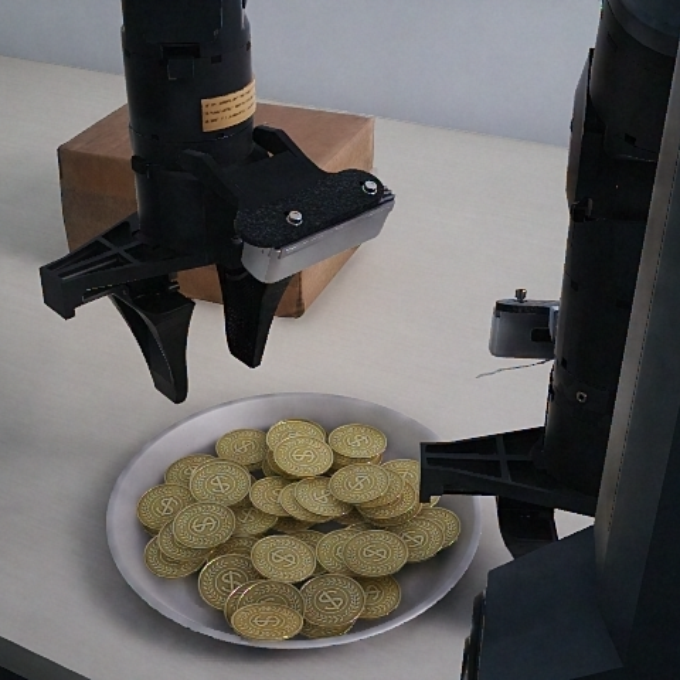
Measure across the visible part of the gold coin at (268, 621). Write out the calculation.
Physical size: about 3.4 cm
Opposite edges: (230, 621), (303, 621)
Apparent size = 303 - 230 = 73 px
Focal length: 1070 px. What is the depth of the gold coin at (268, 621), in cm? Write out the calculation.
Depth = focal length * physical size / apparent size = 1070 * 3.4 / 73 = 49.8 cm
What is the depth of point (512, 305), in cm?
51.0
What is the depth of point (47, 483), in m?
0.625
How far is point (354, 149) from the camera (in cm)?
77.6
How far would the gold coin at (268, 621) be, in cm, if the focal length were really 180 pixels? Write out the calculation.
Depth = focal length * physical size / apparent size = 180 * 3.4 / 73 = 8.4 cm
